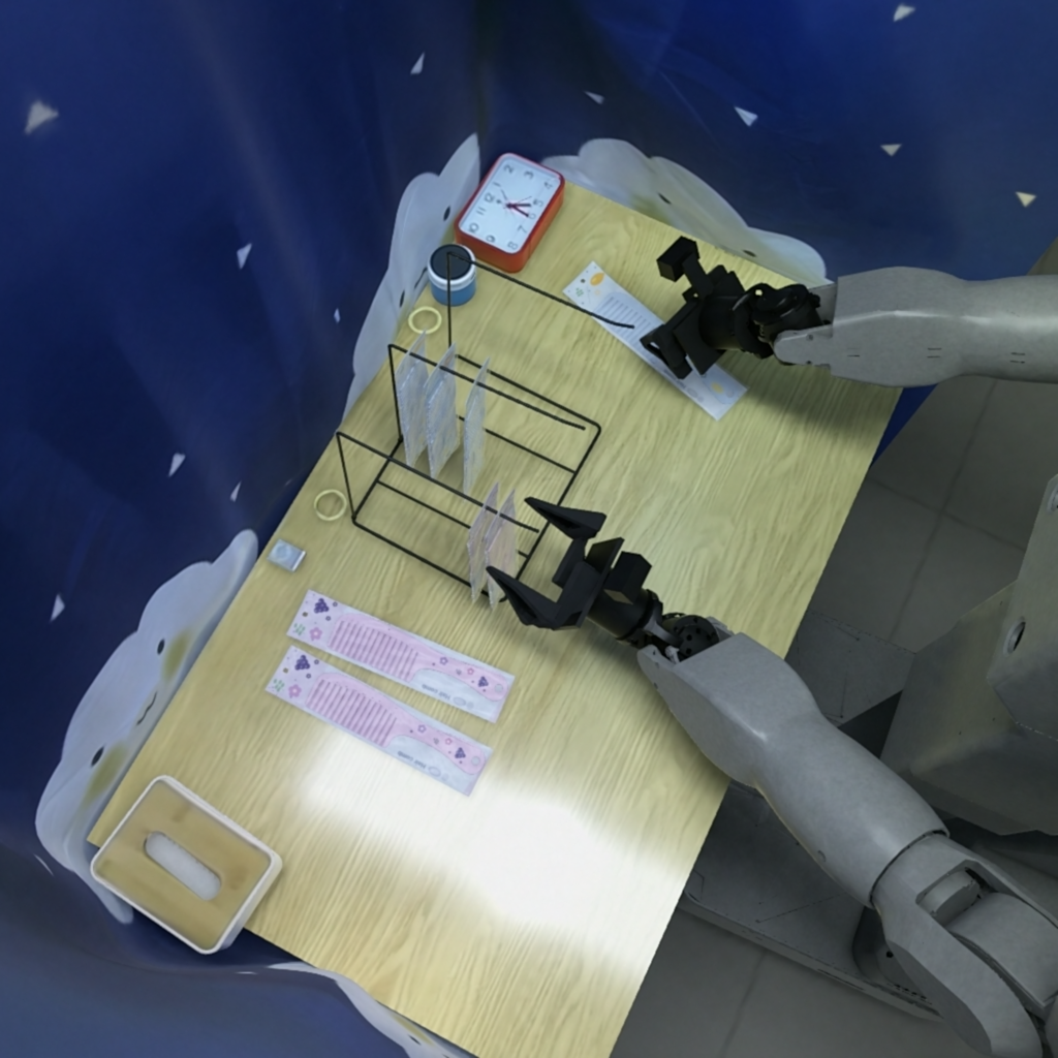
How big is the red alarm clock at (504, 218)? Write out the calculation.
Real span ~ 14.8 cm
Endpoints: (479, 260), (538, 163)
Apparent span = sqrt((538 - 479)**2 + (260 - 163)**2) = 114 px
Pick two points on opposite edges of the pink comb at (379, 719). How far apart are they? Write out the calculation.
Real span ~ 6.1 cm
Endpoints: (366, 744), (392, 695)
Apparent span = sqrt((392 - 366)**2 + (744 - 695)**2) = 55 px
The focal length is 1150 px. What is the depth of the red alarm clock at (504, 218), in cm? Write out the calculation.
Distance from the camera = focal length * real span / apparent span = 1150 * 14.8 / 114 = 149.3 cm
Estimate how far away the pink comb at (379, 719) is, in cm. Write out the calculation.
Distance from the camera = focal length * real span / apparent span = 1150 * 6.1 / 55 = 127.5 cm
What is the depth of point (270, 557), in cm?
134.4
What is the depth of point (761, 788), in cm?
106.1
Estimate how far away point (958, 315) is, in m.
1.09
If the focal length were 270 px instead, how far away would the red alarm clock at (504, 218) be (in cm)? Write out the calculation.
Distance from the camera = focal length * real span / apparent span = 270 * 14.8 / 114 = 35.1 cm
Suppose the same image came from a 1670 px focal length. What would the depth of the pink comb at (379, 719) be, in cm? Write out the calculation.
Distance from the camera = focal length * real span / apparent span = 1670 * 6.1 / 55 = 185.2 cm
